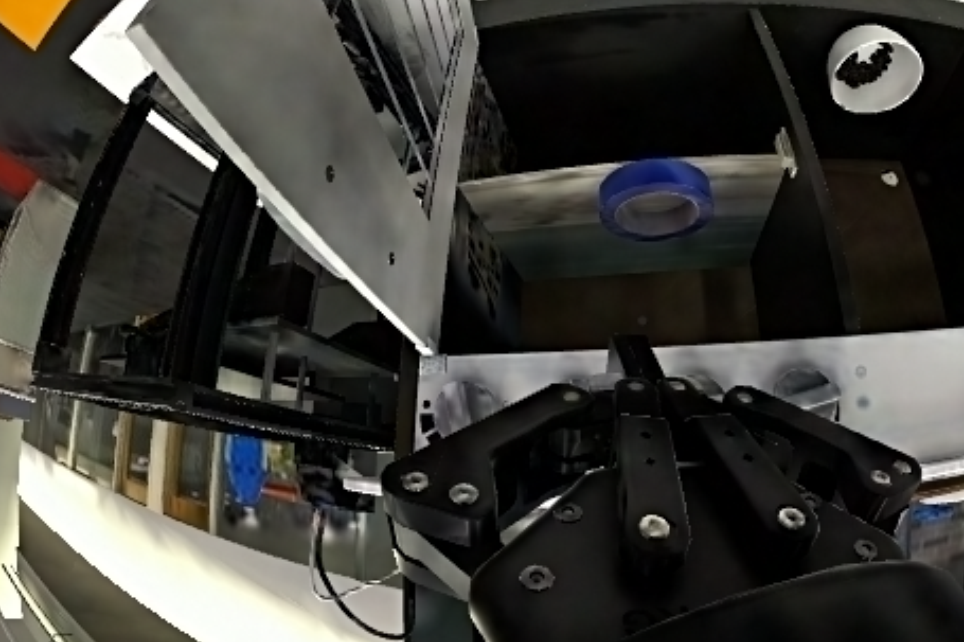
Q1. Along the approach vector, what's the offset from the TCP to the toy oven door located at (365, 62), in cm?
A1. 6.8 centimeters.

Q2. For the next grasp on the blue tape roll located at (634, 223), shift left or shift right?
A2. Right.

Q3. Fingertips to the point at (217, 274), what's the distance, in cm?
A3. 29.1 centimeters.

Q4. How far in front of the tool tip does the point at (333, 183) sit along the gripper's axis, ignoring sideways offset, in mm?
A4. 27 millimeters.

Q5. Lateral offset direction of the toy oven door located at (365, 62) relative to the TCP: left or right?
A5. Left.

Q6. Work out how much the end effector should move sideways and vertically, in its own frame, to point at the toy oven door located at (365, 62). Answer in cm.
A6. 11.4 centimeters to the left, then 12.0 centimeters up.

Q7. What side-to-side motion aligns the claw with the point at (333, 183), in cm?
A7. 11.4 centimeters to the left.

